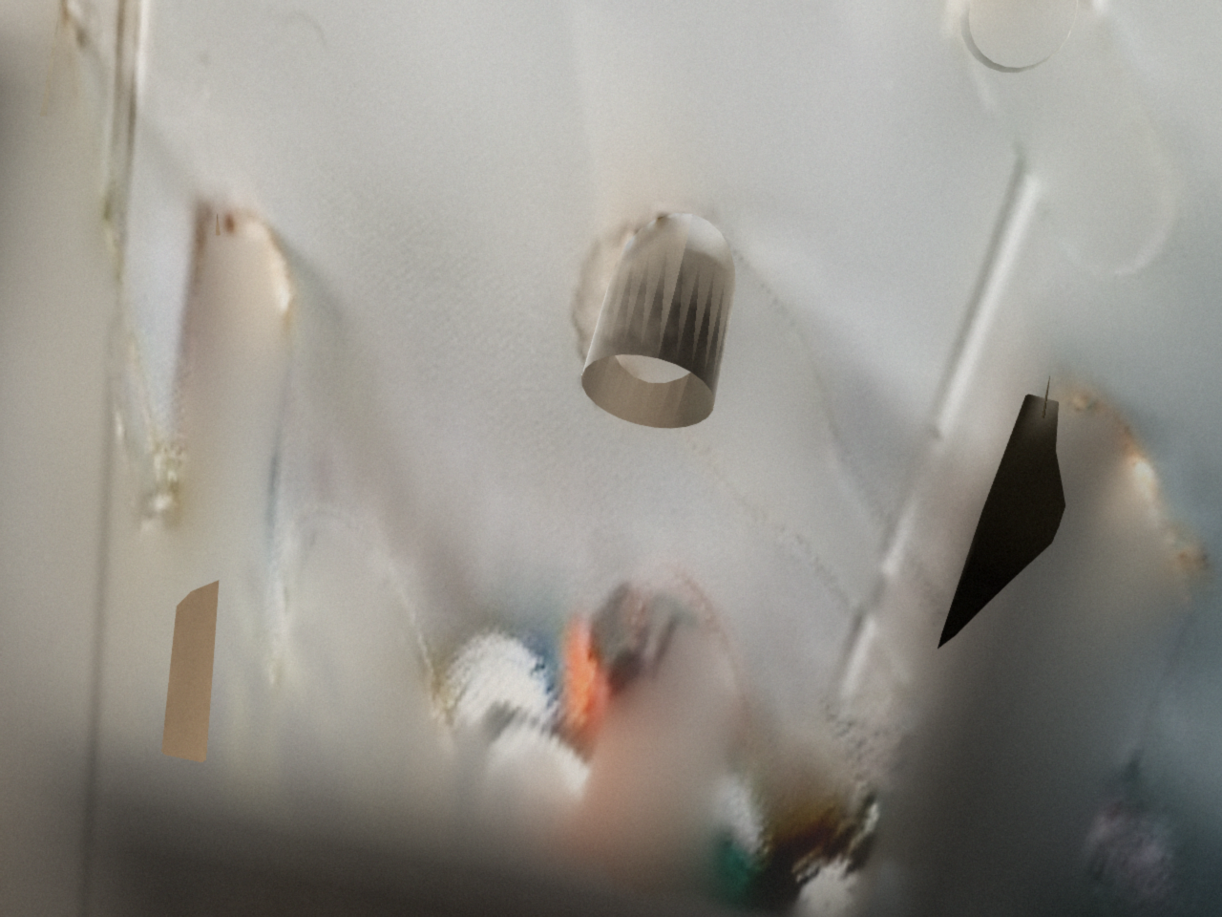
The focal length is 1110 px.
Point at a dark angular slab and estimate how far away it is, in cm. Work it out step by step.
Pixel: (1026, 531)
Endpoints: (983, 508), (1054, 535)
Size in the image = sqrt((1054 - 983)^2 + (535 - 508)^2) = 76 px
Real size: about 3.0 cm
Distance from the camera = focal length * real size / size in the image = 1110 * 3.0 / 76 = 43.8 cm
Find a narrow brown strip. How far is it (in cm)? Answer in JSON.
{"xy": [189, 614], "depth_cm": 45.2}
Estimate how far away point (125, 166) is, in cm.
39.1
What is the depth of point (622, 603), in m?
0.443
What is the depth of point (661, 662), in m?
0.452
